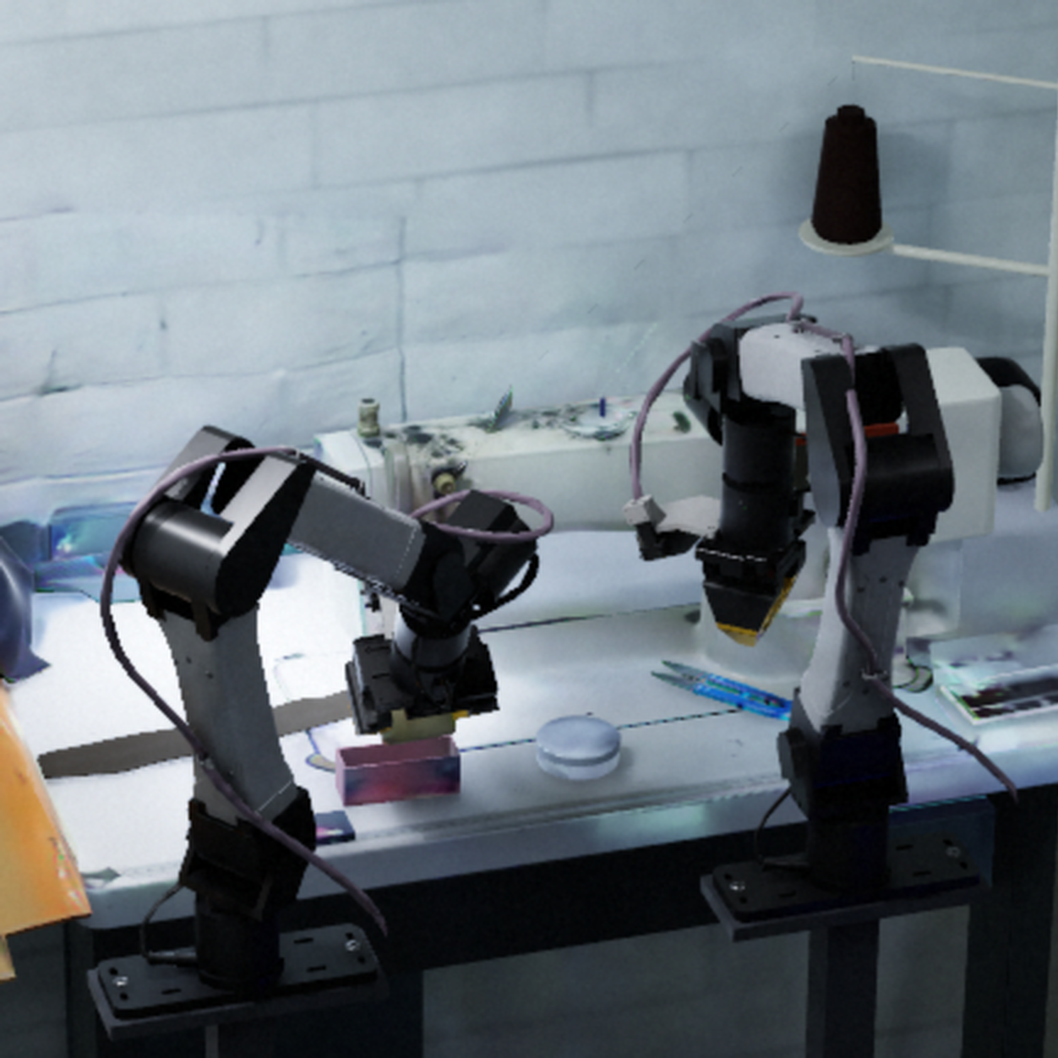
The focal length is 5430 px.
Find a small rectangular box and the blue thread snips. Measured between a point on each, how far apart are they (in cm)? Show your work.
Small rectangular box: at (442, 770), depth: about 427.8 cm
Blue thread snips: at (782, 711), depth: about 441.8 cm
Difference in the image plane: about 26.8 cm
Depth difference = 441.8 - 427.8 = 14.0 cm
Straight-line distance = sqrt(difference in the image plane^2 + depth difference^2) = sqrt(26.8^2 + 14.0^2) = 30.2 cm
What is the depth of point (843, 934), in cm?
418.7
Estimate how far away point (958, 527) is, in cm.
449.4
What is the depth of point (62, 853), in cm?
415.7
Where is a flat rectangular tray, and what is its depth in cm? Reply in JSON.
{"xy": [1054, 691], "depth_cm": 447.6}
